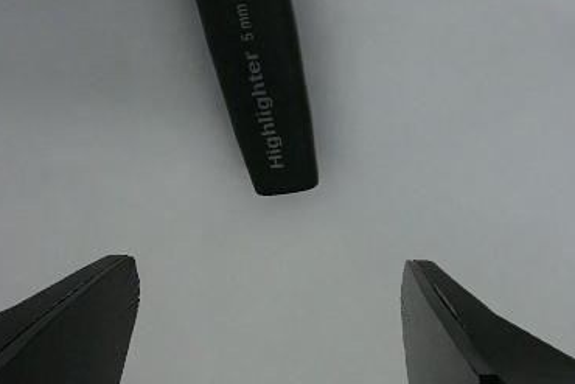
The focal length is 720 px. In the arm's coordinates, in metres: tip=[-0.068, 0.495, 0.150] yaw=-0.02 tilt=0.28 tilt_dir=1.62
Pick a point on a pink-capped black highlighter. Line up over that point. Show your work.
Pink-capped black highlighter: pixel (236, 22)
Spot straight below the gripper: (295, 101)
Offset right in the image ~ -0.015 m
Offset up in the image ~ 0.023 m
Image right, in the arm's axes = (cos(yaw), sin(yaw)) = (cos(-0.02), sin(-0.02)) = (1.000, -0.020)
Image up, in the arm's axes = (-sin(yaw), cos(yaw)) = (0.020, 1.000)
Move = offset right * image right + offset up * image up = -0.015 * (1.000, -0.020) + 0.023 * (0.020, 1.000) = (-0.015, 0.023) m
New position = tip + move = (-0.068, 0.495) + (-0.015, 0.023) = (-0.083, 0.518) m
Distance to move = sqrt((-0.015)**2 + 0.023**2) = 0.027 m
Lined up to begin with (within 0.02 m)? 0.027 >= 0.02, so no
